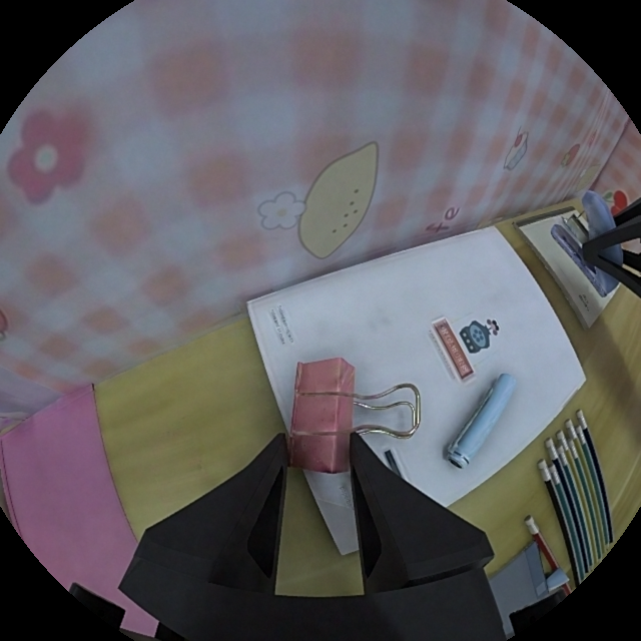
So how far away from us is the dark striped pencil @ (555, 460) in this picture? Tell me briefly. 115 millimeters.
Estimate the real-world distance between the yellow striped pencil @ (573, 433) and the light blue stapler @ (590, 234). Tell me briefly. Around 161 millimeters.
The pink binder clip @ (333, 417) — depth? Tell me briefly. About 103 millimeters from the camera.
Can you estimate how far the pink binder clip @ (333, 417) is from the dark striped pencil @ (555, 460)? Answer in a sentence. My estimate is 188 millimeters.
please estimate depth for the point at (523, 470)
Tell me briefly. Estimated at 121 millimeters.
